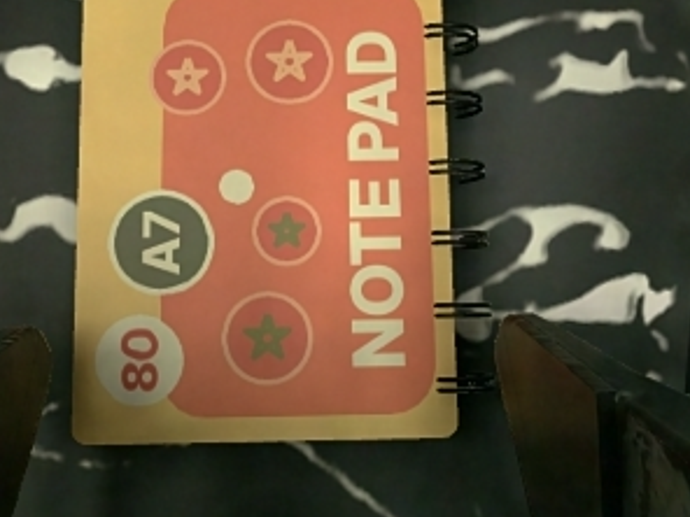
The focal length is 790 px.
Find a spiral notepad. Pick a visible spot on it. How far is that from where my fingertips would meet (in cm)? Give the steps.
Where the fingertips would meet: pixel (272, 308), depth ~ 14.5 cm
Spiral notepad: pixel (252, 220), depth ~ 16.0 cm
Ahead = object depth - fingertip depth = 16.0 - 14.5 = 1.5 cm
Right of the fingertips ~ -0.5 cm
Down from the fingertips ~ -1.6 cm
Total distance = sqrt(ahead**2 + right**2 + down**2) = sqrt(1.5**2 + (-0.5)**2 + (-1.6)**2) = 2.2 cm
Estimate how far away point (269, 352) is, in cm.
15.6
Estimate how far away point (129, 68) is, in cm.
16.4
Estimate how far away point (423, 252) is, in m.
0.159
